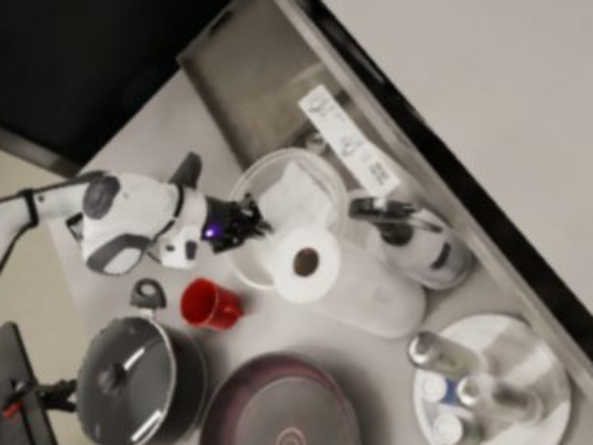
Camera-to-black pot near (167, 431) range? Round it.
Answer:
roughly 4 feet
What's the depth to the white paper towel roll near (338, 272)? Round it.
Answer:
roughly 3 feet
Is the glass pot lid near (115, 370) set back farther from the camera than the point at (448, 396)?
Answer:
yes
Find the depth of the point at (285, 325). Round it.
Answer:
roughly 4 feet
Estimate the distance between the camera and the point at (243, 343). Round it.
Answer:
roughly 4 feet
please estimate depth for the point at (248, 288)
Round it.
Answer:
roughly 5 feet
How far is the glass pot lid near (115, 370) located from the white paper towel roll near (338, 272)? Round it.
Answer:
roughly 2 feet
